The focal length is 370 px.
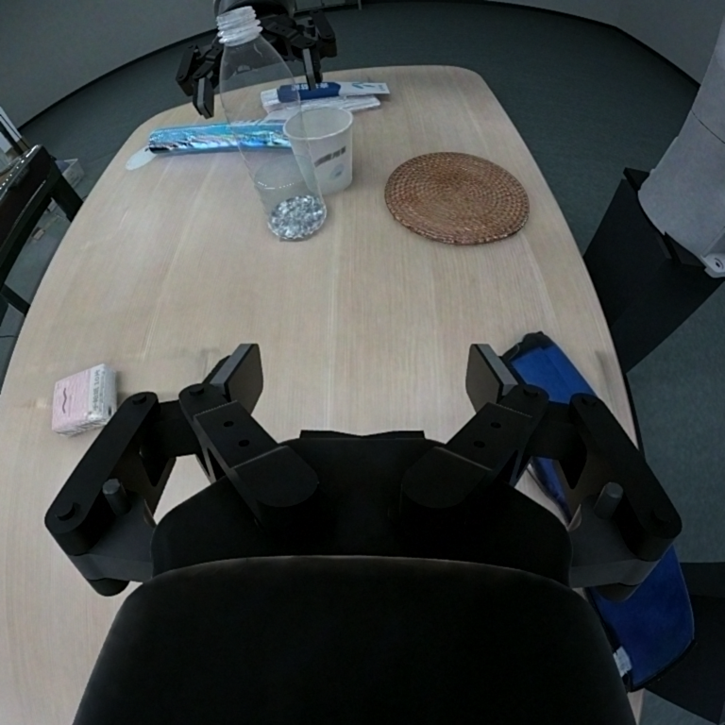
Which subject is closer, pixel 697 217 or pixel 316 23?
pixel 316 23

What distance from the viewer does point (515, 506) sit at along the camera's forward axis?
0.065 m

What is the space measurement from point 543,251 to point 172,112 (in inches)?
29.09

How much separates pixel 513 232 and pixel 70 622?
22.18 inches

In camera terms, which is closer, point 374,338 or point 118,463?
point 118,463

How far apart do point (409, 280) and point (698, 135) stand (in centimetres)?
35.9

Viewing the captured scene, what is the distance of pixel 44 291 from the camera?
38.1 centimetres

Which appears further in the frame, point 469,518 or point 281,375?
point 281,375

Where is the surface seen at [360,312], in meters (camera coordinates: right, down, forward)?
(-0.002, -0.041, 0.304)

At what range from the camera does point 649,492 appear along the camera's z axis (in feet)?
0.201

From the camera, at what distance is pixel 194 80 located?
0.777 ft

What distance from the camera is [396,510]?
0.065m

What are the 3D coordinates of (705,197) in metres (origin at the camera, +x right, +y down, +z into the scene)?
(0.365, -0.175, 0.243)

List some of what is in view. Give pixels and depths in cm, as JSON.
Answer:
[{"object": "brown woven coaster", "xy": [423, 196], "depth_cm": 35.2}, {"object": "clear bottle", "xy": [264, 124], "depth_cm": 22.6}]

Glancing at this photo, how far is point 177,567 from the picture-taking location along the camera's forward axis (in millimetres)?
51

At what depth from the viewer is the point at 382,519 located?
64 mm

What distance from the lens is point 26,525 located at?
0.798 ft

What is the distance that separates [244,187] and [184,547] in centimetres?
43.9
